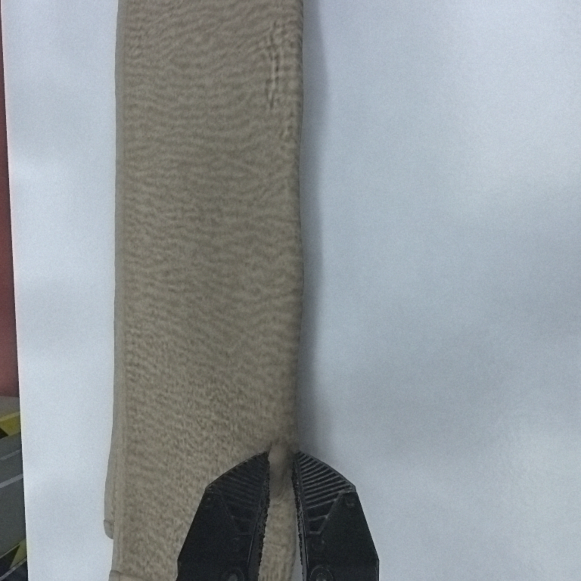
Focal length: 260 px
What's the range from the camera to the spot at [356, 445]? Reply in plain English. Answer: The picture puts the spot at [356, 445] at a depth of 0.154 meters.
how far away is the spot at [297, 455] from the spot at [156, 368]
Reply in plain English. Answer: A string stretched from the spot at [156, 368] to the spot at [297, 455] would measure 0.121 meters.
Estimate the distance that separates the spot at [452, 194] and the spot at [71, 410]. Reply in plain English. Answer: The segment joining the spot at [452, 194] and the spot at [71, 410] has a length of 0.356 meters.
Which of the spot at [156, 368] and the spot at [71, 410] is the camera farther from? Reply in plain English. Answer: Of the pair the spot at [156, 368] and the spot at [71, 410], the one farther out is the spot at [71, 410].
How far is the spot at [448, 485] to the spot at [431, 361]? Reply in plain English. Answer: The distance from the spot at [448, 485] to the spot at [431, 361] is 0.066 meters.
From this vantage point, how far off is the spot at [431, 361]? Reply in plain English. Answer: The camera is separated from the spot at [431, 361] by 0.141 meters.
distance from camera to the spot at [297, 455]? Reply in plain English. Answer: The spot at [297, 455] appears at a camera distance of 0.153 meters.
